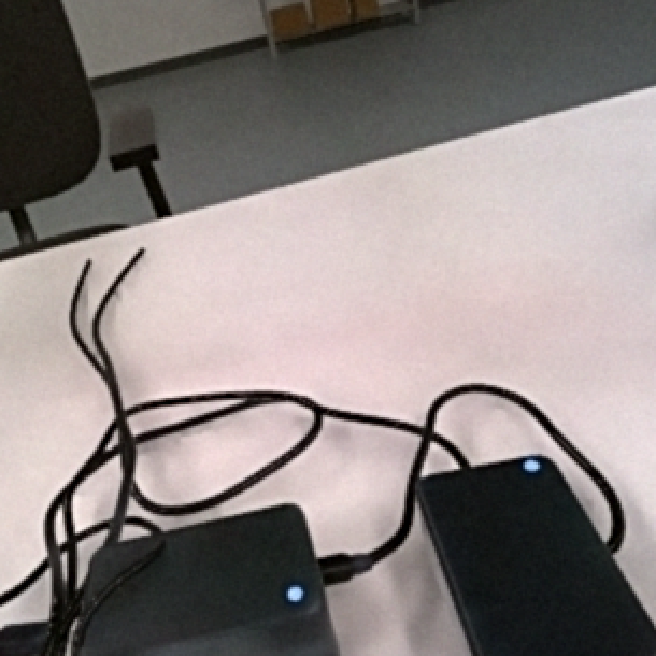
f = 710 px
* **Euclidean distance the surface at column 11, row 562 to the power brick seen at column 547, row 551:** 23 centimetres
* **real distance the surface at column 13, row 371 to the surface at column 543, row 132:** 48 centimetres
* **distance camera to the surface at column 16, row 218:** 139 centimetres
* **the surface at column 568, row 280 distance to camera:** 43 centimetres
